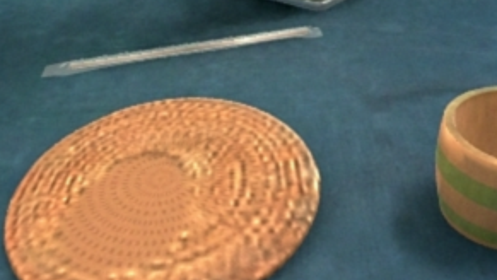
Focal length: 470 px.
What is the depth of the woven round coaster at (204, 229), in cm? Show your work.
Real size ≈ 15.0 cm
Edge pixels: (8, 261), (313, 160)
Size in the image = √((313 - 8)² + (261 - 160)²) = 321 px
Distance from the camera = focal length · real size / size in the image = 470 · 15.0 / 321 = 22.0 cm
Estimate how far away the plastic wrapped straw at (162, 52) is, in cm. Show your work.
Real size ≈ 21.3 cm
Edge pixels: (42, 71), (319, 29)
Size in the image = √((319 - 42)² + (71 - 29)²) = 280 px
Distance from the camera = focal length · real size / size in the image = 470 · 21.3 / 280 = 35.8 cm
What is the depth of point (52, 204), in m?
0.233
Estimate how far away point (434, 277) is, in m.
0.182
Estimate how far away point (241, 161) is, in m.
0.242
